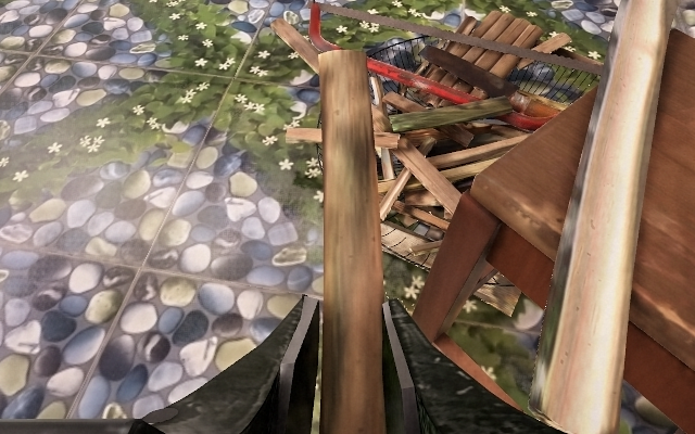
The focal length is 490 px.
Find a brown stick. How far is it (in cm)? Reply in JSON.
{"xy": [345, 380], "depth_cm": 13.7}
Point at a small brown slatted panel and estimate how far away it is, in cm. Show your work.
Pixel: (497, 27)
Opposite edges: (464, 19), (569, 43)
Size in the image = √((569 - 464)² + (43 - 19)²) = 108 px
Actual size ≈ 18.0 cm
Distance from the camera = focal length · actual size / size in the image = 490 · 18.0 / 108 = 81.7 cm
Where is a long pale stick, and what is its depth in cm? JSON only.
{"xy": [596, 342], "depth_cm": 22.5}
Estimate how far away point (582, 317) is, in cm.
23.1
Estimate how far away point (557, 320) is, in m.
0.225
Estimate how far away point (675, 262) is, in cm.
25.2
